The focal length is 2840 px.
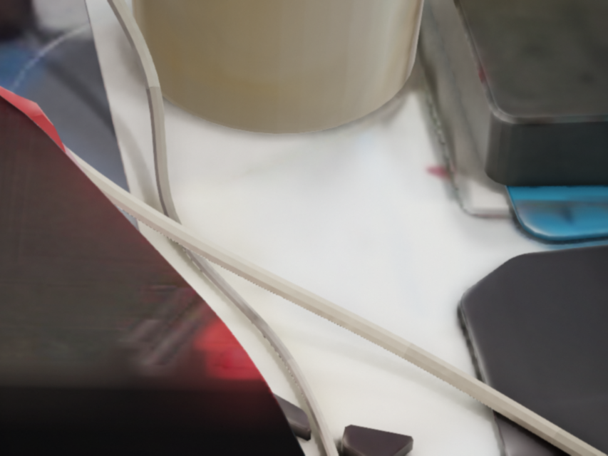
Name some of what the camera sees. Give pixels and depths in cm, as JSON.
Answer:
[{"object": "white cable", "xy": [192, 239], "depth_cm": 57.5}, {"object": "blue silicone mat", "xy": [542, 204], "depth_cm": 61.6}]

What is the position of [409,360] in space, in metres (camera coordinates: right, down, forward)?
(0.021, 0.027, 0.574)

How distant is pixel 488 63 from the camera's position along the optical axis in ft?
2.044

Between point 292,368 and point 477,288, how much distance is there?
0.047 m

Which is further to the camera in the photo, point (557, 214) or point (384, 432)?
point (557, 214)

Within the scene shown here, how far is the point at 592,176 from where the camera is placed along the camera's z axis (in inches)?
24.39

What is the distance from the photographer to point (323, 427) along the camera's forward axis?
22.09 inches

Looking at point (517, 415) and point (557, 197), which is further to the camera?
point (557, 197)

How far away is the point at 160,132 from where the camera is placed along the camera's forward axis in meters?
0.614

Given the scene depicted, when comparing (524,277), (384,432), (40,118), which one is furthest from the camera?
(524,277)

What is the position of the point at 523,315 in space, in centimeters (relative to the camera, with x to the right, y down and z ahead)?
(4.5, 1.8, 58.9)

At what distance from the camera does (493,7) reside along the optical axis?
63.9 centimetres

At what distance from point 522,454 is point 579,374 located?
0.087 ft

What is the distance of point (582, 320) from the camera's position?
0.589 meters

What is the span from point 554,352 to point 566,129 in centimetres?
5.5

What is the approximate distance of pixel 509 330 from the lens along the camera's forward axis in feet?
1.922

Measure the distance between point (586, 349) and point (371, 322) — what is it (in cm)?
4.5

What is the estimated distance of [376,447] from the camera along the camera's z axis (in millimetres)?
557
